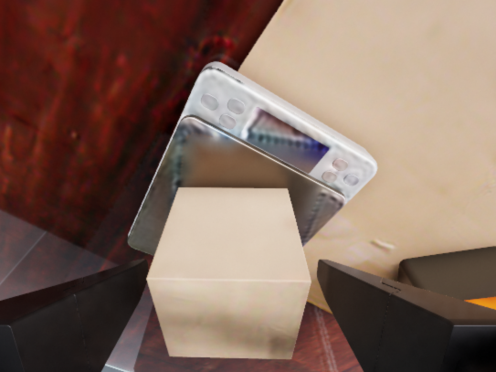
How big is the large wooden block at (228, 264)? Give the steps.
Physical span ≈ 8.1 cm
Endpoints: (227, 358), (230, 188)
Span in the image = √((230 - 227)² + (358 - 188)²) = 170 px
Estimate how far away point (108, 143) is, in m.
0.159
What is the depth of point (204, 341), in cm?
11.9
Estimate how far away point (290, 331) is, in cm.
11.3
